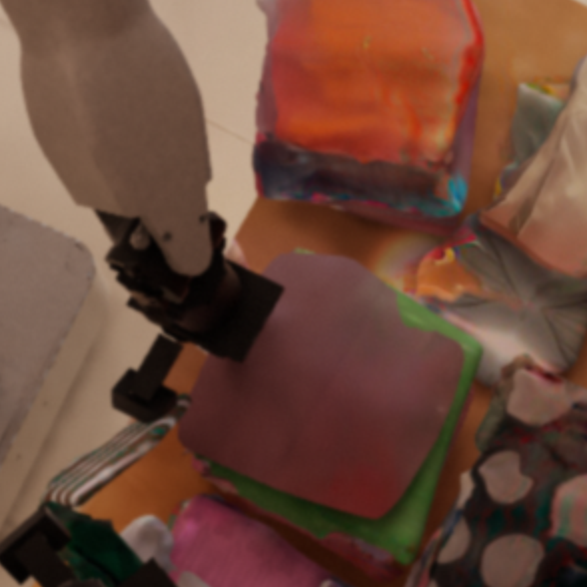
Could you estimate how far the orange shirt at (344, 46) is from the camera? ~191 centimeters.
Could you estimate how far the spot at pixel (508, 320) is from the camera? ~202 centimeters.
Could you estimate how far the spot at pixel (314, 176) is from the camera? ~199 centimeters.
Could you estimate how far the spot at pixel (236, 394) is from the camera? ~169 centimeters.
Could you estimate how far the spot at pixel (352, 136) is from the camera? ~191 centimeters.
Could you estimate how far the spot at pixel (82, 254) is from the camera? ~283 centimeters.
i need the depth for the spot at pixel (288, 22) ~194 centimeters.
